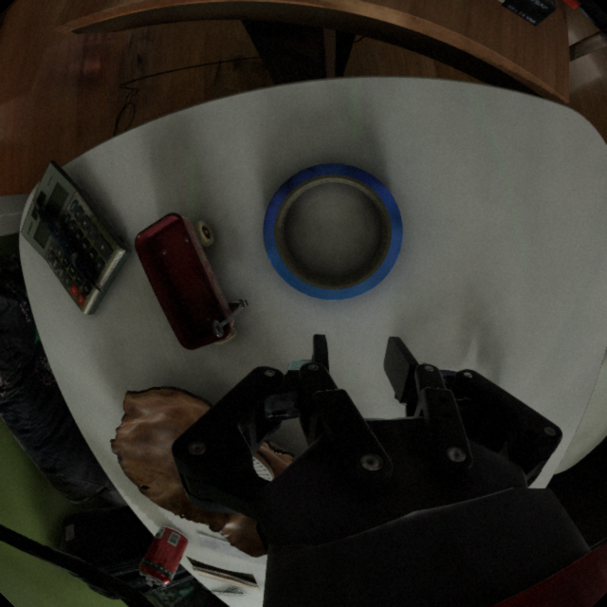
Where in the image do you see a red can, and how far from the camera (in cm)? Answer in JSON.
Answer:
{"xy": [174, 547], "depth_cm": 36.3}

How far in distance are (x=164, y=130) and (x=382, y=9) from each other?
22.0 cm

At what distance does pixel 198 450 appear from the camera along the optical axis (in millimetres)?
70

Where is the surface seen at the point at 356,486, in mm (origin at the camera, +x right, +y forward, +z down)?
(13, 62, 46)

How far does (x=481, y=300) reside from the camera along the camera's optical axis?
21.5 cm

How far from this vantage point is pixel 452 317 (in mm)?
222

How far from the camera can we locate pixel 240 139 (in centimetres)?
20.0

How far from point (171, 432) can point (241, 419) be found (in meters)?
0.250

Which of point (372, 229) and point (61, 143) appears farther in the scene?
point (61, 143)

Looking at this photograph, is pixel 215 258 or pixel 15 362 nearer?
pixel 215 258

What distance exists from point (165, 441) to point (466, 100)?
446 millimetres

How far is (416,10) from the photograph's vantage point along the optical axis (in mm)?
139

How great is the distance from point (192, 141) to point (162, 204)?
60 mm

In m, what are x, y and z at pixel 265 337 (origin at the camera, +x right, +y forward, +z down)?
(-0.033, 0.248, 0.029)

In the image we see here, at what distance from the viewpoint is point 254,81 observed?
2.527 ft

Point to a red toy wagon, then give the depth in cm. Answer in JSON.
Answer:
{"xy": [161, 247], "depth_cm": 20.7}

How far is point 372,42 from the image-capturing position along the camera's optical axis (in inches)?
26.98

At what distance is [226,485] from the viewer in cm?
6.8

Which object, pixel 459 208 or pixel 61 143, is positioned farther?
pixel 61 143
